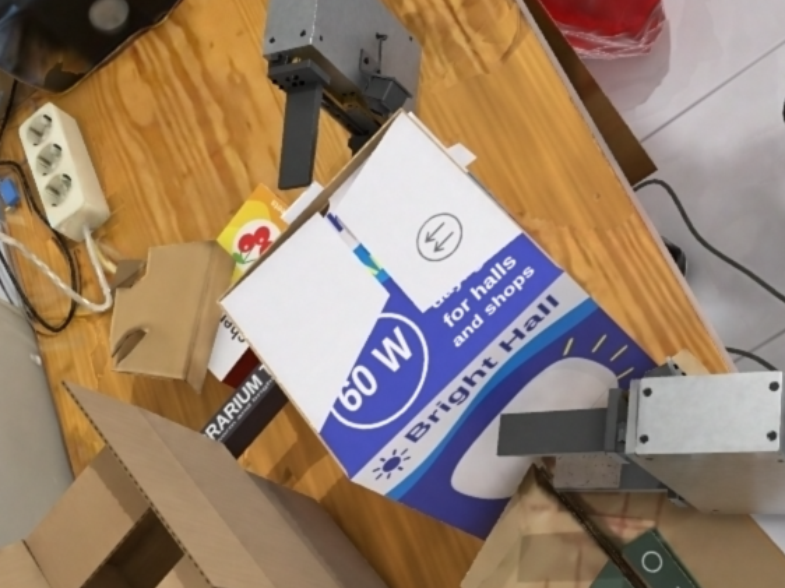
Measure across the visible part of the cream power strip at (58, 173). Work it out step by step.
True span ~ 6.2 cm
Opposite edges: (36, 182), (90, 162)
Span in pixels = sqrt((90 - 36)**2 + (182 - 162)**2) = 58 px
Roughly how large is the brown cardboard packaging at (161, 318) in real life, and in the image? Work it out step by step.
True span ~ 12.6 cm
Opposite edges: (145, 377), (182, 243)
Span in pixels = sqrt((182 - 145)**2 + (377 - 243)**2) = 139 px
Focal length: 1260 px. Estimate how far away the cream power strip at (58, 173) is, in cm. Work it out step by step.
Distance from the camera = focal length * true span / span in pixels = 1260 * 6.2 / 58 = 134.7 cm
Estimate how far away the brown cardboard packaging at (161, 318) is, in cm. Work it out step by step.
Distance from the camera = focal length * true span / span in pixels = 1260 * 12.6 / 139 = 114.2 cm
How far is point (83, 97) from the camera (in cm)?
140.1
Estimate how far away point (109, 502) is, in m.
0.891
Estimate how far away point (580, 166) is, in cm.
105.7
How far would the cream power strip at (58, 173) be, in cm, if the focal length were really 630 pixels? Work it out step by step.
Distance from the camera = focal length * true span / span in pixels = 630 * 6.2 / 58 = 67.3 cm
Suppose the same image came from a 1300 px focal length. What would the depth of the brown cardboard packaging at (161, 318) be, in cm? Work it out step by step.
Distance from the camera = focal length * true span / span in pixels = 1300 * 12.6 / 139 = 117.8 cm
